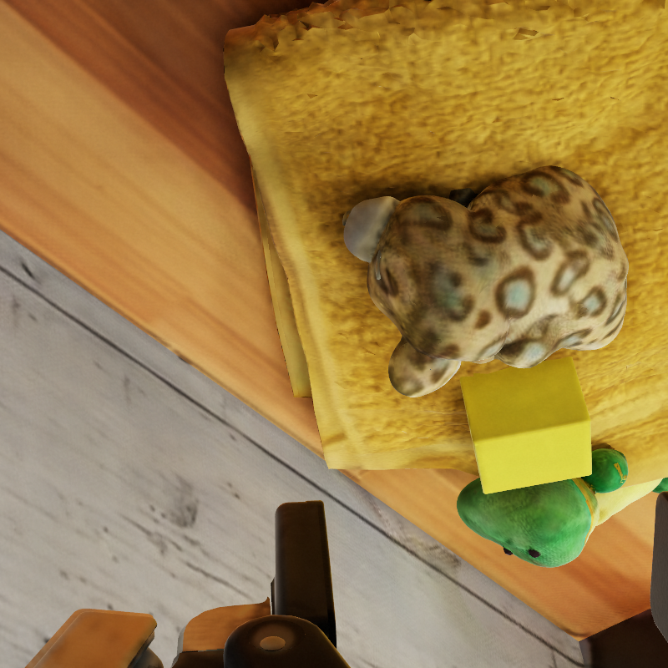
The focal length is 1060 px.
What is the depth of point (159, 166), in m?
0.266
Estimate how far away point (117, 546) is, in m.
0.247
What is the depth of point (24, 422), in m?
0.246
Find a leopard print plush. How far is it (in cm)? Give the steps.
Pixel: (466, 271)
Edges: (374, 303), (619, 239)
Span in the image = √((619 - 374)² + (303 - 239)²) = 253 px
Physical span ≈ 5.6 cm
Distance = focal length · physical span / span in the image = 1060 · 5.6 / 253 = 23.5 cm
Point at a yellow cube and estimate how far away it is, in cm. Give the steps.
Pixel: (501, 410)
Edges: (471, 436), (588, 413)
Span in the image = √((588 - 471)² + (436 - 413)²) = 119 px
Physical span ≈ 2.9 cm
Distance = focal length · physical span / span in the image = 1060 · 2.9 / 119 = 25.8 cm
